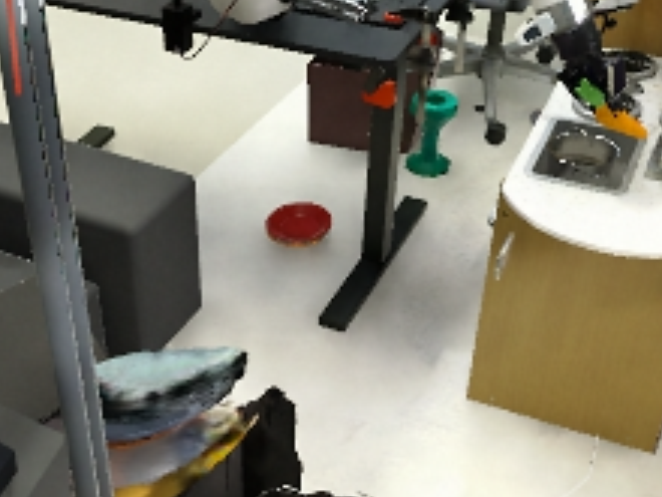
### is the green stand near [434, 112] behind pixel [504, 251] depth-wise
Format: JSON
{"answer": true}

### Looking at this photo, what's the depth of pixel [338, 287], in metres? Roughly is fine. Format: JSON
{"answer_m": 2.6}

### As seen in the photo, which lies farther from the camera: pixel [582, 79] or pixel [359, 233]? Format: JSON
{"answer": "pixel [359, 233]"}

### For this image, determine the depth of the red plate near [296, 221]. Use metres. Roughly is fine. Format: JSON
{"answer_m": 2.8}

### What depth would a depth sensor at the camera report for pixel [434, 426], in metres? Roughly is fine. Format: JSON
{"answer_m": 2.2}

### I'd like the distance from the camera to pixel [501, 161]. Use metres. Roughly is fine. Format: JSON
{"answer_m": 3.1}

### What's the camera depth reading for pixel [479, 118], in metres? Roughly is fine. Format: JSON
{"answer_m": 3.3}

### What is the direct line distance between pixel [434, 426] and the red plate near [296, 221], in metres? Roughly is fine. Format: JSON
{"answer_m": 0.8}

